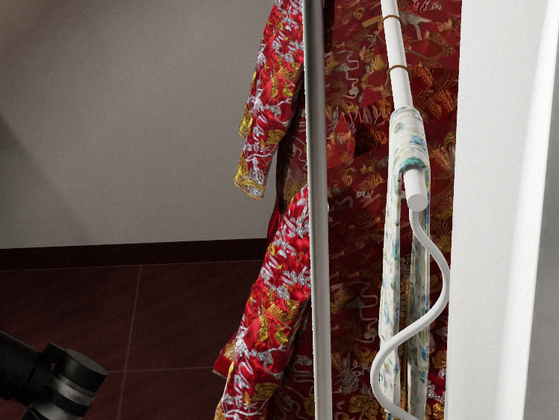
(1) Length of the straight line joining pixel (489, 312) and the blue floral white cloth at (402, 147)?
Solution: about 36 cm
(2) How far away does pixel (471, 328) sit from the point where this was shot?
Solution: about 132 cm
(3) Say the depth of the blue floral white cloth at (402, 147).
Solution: about 150 cm
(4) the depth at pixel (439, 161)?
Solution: about 174 cm
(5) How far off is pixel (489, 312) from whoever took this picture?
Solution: about 119 cm
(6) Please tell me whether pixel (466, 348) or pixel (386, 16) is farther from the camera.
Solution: pixel (386, 16)
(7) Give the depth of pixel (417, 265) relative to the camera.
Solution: about 164 cm
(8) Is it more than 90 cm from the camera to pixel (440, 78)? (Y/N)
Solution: Y
